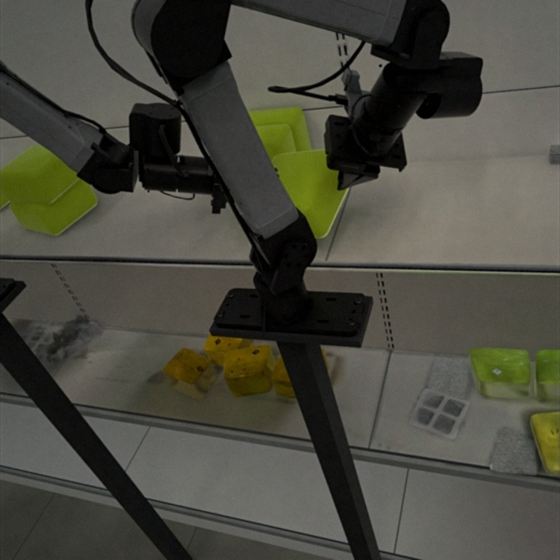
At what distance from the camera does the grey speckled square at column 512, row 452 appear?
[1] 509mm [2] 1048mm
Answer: 2
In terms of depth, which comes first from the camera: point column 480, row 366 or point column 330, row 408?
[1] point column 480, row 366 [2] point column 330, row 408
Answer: 2
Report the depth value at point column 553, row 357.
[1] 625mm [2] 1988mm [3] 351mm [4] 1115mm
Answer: 4
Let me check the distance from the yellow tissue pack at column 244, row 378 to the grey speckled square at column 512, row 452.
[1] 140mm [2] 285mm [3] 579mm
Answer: 3
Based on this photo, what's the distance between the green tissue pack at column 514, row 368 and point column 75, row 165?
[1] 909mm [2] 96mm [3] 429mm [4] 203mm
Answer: 1
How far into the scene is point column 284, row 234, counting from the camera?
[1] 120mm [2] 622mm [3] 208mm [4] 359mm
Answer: 2
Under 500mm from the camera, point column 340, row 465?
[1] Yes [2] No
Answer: 2
